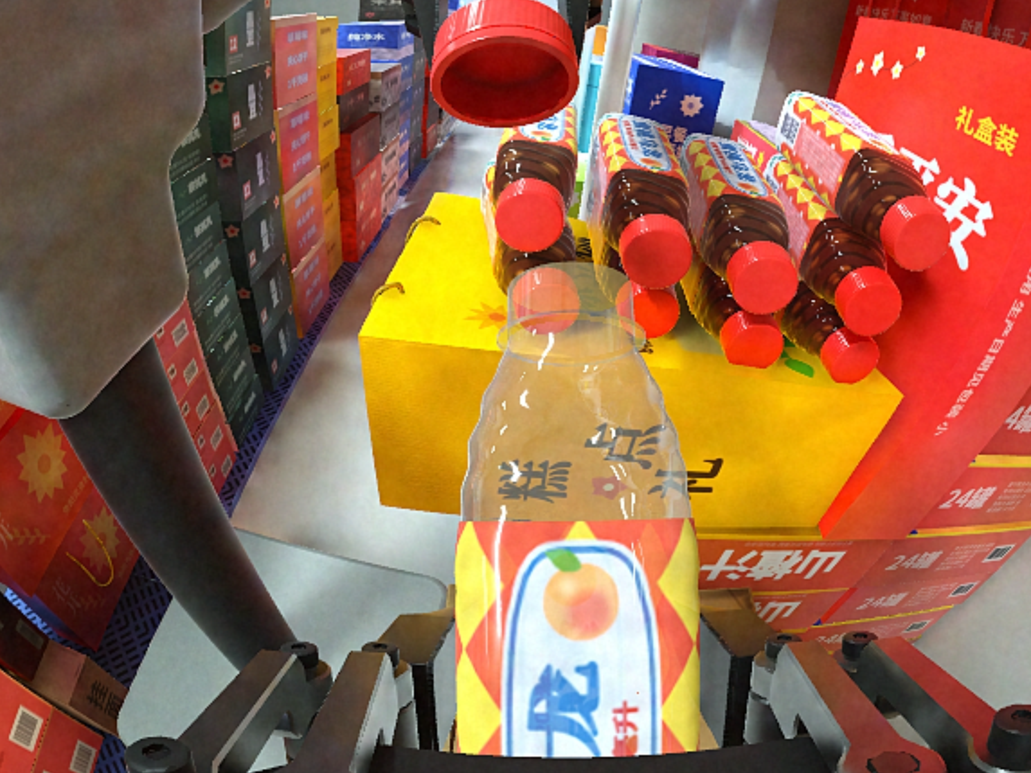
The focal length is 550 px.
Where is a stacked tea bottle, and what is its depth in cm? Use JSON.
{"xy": [815, 132], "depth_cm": 32.3}
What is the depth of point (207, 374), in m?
1.301
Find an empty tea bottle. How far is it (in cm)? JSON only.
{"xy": [571, 383], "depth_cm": 11.7}
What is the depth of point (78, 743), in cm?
65.6
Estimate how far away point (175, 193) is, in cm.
102.3
